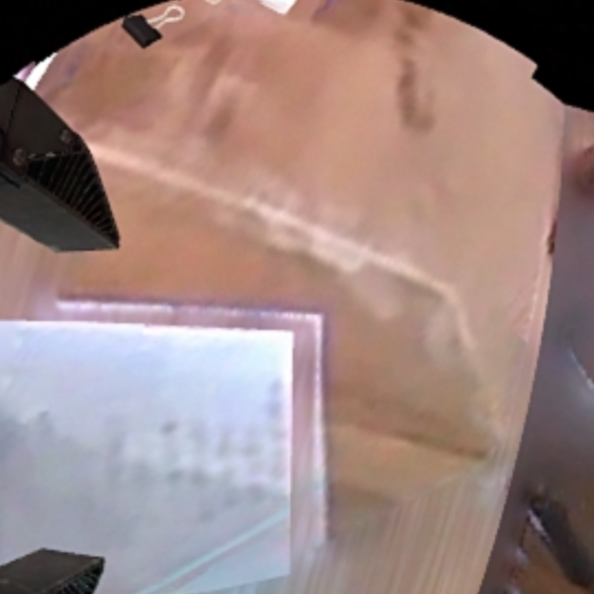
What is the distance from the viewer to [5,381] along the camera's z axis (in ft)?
0.660

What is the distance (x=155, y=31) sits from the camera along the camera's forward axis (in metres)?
0.245

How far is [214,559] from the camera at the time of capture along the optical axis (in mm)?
230

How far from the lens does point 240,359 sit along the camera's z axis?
0.812 ft

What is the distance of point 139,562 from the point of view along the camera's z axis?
0.705ft

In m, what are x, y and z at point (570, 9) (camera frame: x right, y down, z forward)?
(0.009, -0.010, 0.014)

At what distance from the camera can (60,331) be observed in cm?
21.4

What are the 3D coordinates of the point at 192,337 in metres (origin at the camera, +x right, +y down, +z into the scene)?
(-0.049, 0.019, 0.239)

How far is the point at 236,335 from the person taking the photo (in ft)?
0.813

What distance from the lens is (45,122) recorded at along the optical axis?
0.401ft

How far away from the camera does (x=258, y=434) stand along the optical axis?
24.7 centimetres

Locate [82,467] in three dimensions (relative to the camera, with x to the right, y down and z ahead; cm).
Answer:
(-9.9, 7.5, 21.1)
